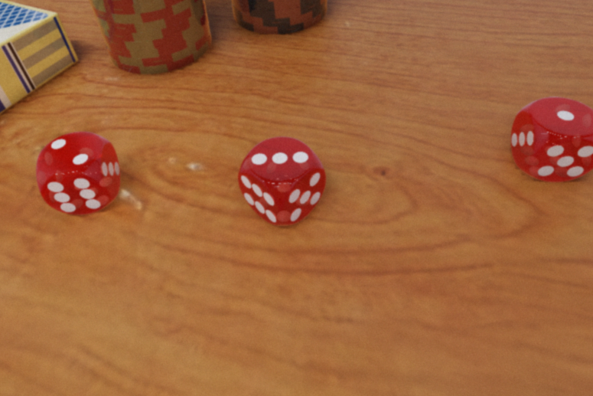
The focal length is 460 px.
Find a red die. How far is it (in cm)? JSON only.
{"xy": [81, 158], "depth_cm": 11.2}
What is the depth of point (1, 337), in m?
0.097
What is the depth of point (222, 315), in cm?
9.7
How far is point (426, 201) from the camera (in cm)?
11.5
